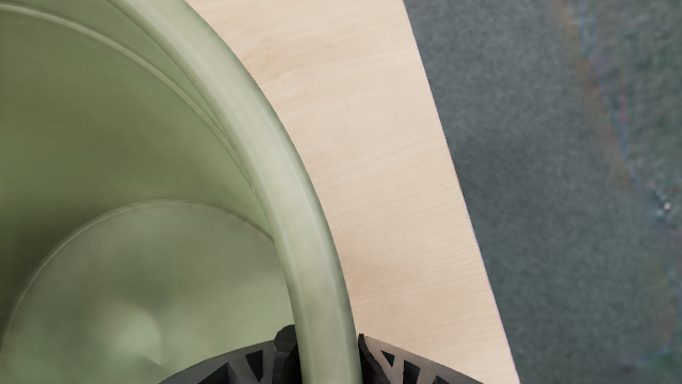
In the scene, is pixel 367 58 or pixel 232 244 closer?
pixel 232 244

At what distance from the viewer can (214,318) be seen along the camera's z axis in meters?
0.291

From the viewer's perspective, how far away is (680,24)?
95.8 centimetres

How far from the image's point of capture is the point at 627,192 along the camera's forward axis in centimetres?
90.7

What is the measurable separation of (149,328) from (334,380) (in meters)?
0.225

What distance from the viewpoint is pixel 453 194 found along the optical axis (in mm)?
321

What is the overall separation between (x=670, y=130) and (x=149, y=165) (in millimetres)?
898

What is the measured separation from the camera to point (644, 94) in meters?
0.938

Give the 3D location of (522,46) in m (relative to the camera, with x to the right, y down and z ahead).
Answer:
(0.296, -0.237, 0.970)

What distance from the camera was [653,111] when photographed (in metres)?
0.931

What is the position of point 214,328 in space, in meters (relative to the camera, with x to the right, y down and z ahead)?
(-0.061, 0.066, 0.290)

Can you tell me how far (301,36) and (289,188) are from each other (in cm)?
26.6

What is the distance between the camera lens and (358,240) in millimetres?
319

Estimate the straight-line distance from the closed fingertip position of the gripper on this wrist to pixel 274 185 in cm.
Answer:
4.5

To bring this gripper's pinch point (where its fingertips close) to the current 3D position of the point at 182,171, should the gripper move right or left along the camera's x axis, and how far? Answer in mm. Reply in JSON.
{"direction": "left", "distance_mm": 63}

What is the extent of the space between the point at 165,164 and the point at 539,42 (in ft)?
2.816

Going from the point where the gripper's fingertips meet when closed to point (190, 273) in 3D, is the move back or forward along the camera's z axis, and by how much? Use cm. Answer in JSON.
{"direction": "forward", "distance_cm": 17.7}

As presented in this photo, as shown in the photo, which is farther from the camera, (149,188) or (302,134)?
(302,134)

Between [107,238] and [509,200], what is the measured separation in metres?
0.723

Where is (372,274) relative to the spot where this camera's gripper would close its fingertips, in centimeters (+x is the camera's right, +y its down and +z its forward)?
(1.9, 0.6, 19.5)

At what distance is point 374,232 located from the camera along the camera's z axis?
1.048 feet

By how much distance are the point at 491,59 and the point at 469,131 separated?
12.9 centimetres

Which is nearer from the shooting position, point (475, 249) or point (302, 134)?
point (475, 249)

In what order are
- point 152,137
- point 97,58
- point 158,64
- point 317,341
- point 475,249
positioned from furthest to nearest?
point 475,249, point 152,137, point 97,58, point 158,64, point 317,341

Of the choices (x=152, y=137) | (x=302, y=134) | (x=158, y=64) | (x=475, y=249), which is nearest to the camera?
(x=158, y=64)

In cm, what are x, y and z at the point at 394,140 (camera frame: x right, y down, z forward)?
(3.0, -2.9, 33.0)

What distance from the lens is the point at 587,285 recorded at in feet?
2.895
